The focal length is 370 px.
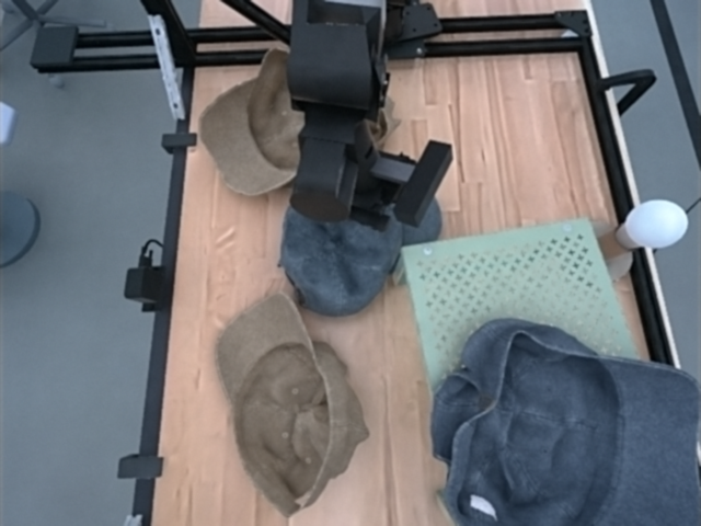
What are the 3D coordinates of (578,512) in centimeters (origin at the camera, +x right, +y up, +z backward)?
(21.1, -23.0, -34.1)

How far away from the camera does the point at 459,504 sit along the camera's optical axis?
1.112 ft

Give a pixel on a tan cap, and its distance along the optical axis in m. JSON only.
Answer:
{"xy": [271, 389], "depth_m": 0.527}

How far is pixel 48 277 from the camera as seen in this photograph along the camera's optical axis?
1.486 metres

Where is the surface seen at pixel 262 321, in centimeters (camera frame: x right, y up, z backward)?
(-13.3, -8.8, -55.7)

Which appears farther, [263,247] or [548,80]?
[548,80]

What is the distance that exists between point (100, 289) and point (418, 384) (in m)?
1.437

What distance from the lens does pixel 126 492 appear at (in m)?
1.274

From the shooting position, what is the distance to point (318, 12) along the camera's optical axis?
29.0 centimetres

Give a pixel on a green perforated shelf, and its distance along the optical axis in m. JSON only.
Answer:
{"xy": [425, 326], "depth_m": 0.412}

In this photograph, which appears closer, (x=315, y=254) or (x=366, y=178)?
(x=366, y=178)

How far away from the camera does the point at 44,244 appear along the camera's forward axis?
59.99 inches

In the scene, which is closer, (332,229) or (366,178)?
(366,178)

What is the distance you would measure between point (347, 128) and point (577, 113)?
0.546 metres

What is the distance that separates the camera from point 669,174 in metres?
1.541

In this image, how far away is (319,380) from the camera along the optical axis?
1.780ft

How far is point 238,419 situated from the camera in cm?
50.3

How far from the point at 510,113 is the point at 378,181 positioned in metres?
0.383

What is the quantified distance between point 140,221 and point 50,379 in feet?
2.214
